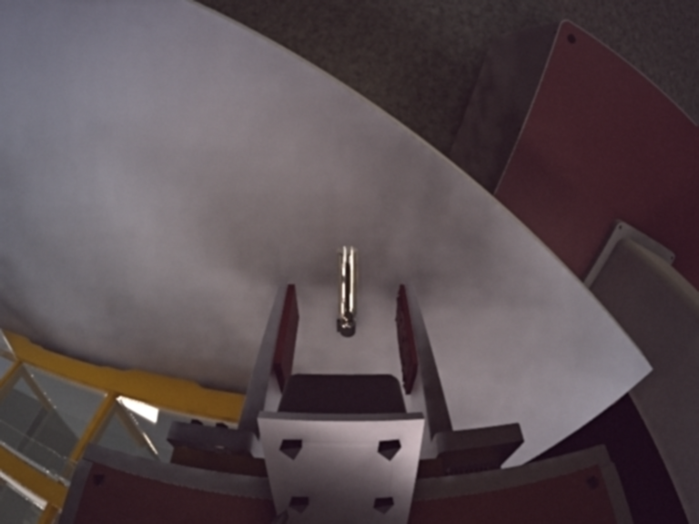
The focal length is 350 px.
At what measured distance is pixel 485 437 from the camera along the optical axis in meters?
0.081

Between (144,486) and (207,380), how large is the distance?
152 mm

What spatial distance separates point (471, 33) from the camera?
1.789 feet

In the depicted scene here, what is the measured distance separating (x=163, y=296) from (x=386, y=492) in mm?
164

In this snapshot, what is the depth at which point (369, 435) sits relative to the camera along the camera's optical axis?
2.03 inches

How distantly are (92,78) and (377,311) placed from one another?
0.181 meters

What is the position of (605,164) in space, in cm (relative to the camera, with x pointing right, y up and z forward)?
(33.8, 12.9, 35.7)

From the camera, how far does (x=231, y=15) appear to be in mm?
547

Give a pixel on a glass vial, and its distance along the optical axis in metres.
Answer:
(346, 329), 0.166 metres

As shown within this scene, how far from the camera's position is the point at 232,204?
14.4cm

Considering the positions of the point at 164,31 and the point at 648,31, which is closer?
the point at 164,31

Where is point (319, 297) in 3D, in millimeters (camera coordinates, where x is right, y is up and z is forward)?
(-14, -17, 167)

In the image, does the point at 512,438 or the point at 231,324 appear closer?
the point at 512,438

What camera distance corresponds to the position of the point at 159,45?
10.9 centimetres

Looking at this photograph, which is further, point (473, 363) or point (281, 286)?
point (473, 363)

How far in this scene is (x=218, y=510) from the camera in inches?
2.46

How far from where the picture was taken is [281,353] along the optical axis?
0.116m

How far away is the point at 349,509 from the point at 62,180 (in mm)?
201
